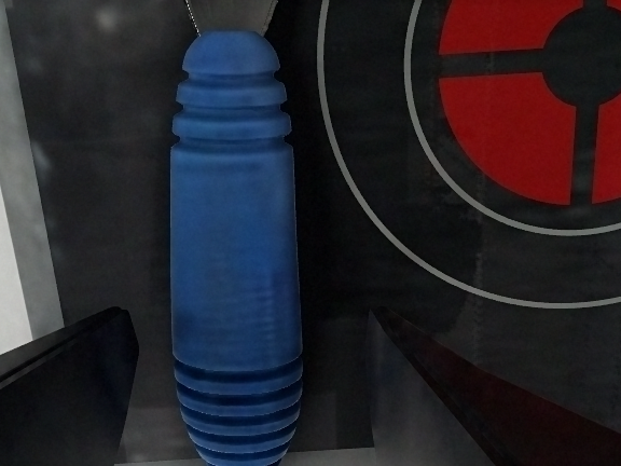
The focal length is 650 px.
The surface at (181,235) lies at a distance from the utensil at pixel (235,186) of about 0.012 m.
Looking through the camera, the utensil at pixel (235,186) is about 0.099 m away.
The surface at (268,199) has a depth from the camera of 0.100 m.
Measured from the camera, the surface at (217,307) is 0.103 m away.
